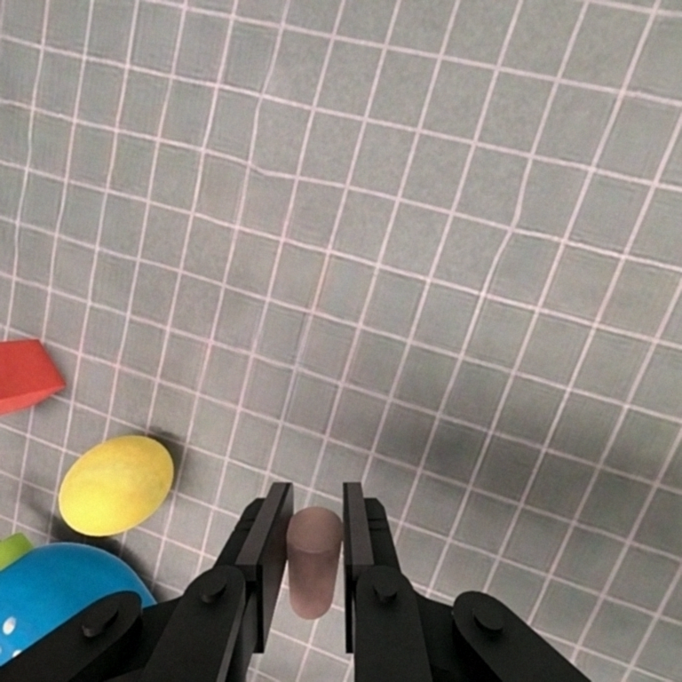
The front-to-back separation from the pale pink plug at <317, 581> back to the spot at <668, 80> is 8.1cm.
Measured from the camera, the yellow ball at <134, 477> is 18.6cm away.
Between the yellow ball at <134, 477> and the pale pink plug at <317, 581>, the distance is 16.9cm.
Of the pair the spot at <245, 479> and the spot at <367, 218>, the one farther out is the spot at <245, 479>.
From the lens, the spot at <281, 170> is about 20.1cm away.
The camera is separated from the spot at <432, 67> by 18.2cm.
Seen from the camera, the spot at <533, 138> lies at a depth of 17.8cm.
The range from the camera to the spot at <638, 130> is 17.0cm.
